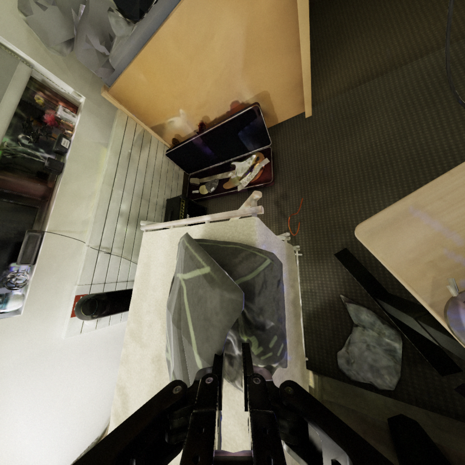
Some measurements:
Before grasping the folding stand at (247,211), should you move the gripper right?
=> Yes.
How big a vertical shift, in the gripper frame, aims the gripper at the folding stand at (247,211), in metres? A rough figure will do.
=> Target offset 0.17 meters up.
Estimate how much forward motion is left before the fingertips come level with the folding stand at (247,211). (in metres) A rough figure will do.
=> 0.12 meters ahead.
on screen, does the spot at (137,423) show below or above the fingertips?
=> In the 2D image, the spot at (137,423) is below the fingertips.
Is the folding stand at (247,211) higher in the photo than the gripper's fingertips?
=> Yes.
